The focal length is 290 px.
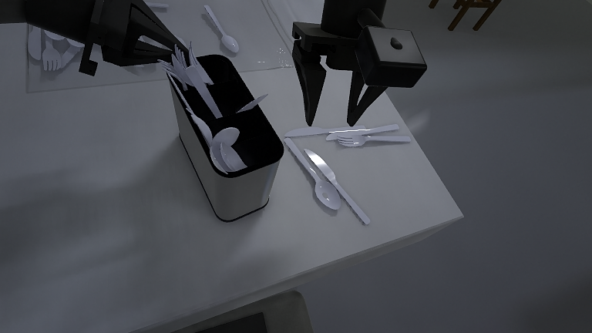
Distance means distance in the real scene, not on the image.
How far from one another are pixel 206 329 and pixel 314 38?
79.6 centimetres

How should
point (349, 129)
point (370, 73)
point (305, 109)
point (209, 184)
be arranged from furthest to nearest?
1. point (349, 129)
2. point (209, 184)
3. point (305, 109)
4. point (370, 73)

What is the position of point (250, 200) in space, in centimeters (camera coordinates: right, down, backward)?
(-5.9, 4.4, -37.6)

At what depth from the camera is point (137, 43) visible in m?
0.343

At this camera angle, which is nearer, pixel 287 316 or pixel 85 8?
pixel 85 8

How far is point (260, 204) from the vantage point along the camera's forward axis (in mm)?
408

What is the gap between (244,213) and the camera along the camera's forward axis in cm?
40.5

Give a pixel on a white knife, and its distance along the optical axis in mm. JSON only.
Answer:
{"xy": [317, 161], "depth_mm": 489}

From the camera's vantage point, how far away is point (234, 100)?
0.404m

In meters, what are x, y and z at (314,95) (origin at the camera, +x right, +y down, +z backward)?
(0.018, -0.072, -0.295)

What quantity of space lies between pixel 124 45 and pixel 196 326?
2.419 ft

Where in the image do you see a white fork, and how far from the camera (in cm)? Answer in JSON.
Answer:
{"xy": [360, 140], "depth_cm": 53.0}

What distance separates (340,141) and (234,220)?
0.230m

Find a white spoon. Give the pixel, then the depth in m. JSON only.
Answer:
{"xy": [227, 139], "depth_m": 0.299}

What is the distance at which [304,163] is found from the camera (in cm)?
47.4

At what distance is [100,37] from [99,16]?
1.8 centimetres

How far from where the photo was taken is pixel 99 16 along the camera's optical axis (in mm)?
265

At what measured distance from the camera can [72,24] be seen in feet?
0.899

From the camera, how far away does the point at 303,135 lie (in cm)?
51.1

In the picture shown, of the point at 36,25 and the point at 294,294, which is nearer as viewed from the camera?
the point at 36,25
